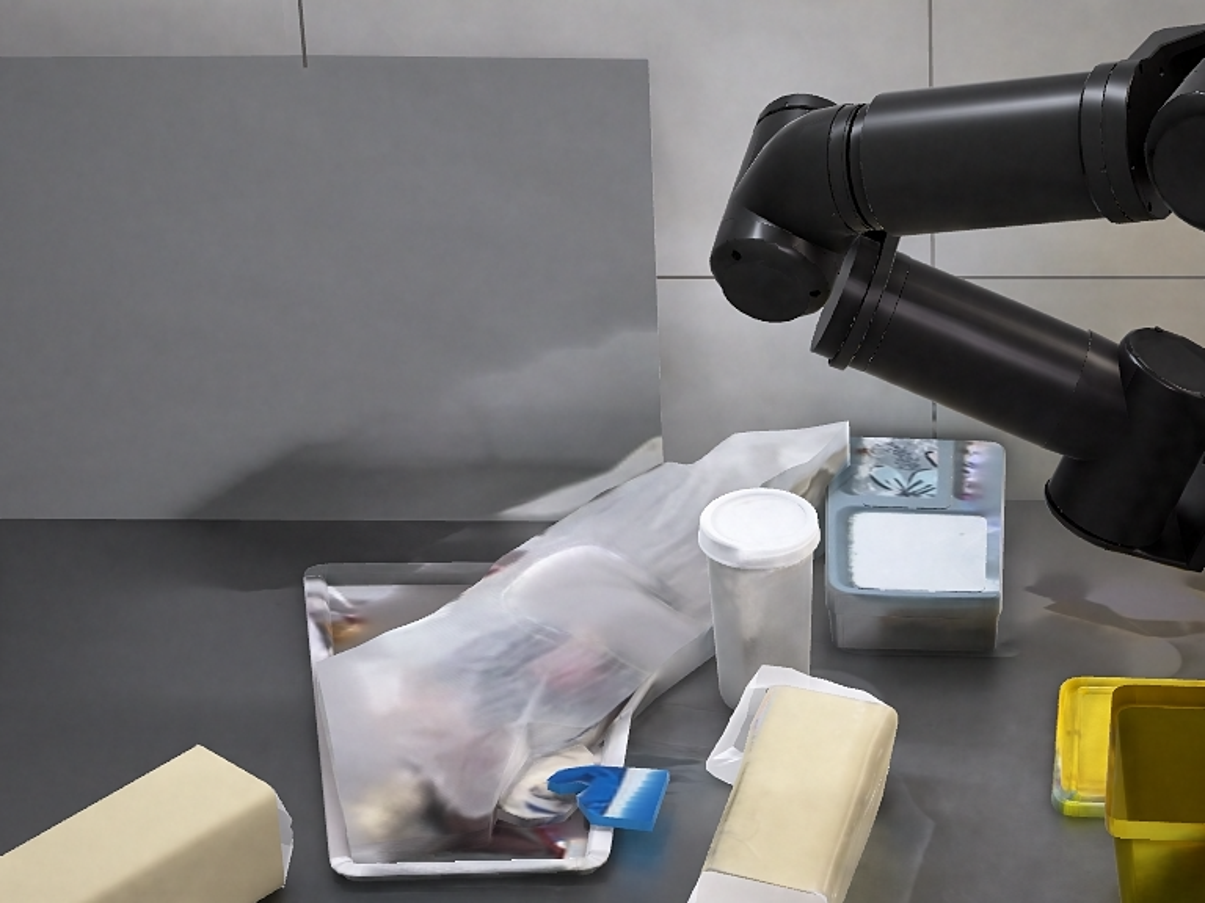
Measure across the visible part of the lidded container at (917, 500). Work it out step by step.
Physical size ≈ 12.5 cm
Edge pixels: (825, 542), (1002, 546)
Size in the image = √((1002 − 825)² + (546 − 542)²) = 177 px
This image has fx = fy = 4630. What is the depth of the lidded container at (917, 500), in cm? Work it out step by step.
Distance = focal length × physical size ÷ size in the image = 4630 × 12.5 ÷ 177 = 327.0 cm
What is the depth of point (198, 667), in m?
3.27
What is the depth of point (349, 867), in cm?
303.0
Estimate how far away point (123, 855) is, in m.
2.93
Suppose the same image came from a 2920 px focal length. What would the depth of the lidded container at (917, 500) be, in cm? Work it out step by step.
Distance = focal length × physical size ÷ size in the image = 2920 × 12.5 ÷ 177 = 206.2 cm
